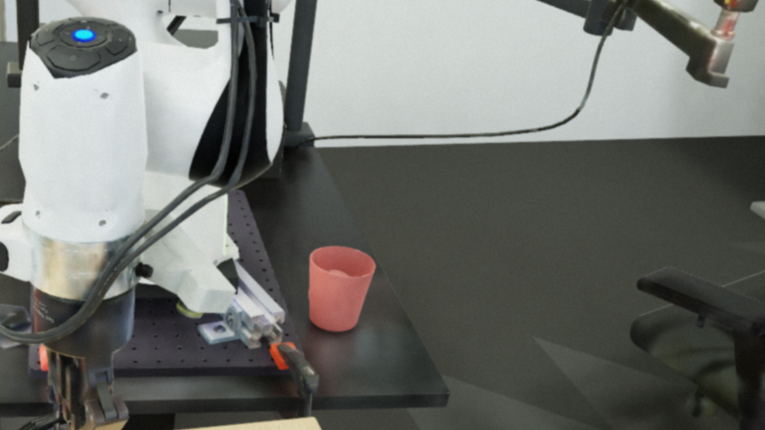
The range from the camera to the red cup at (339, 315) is 1.20 metres.
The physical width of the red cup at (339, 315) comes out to 0.07 metres.
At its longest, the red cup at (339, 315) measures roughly 0.10 metres.
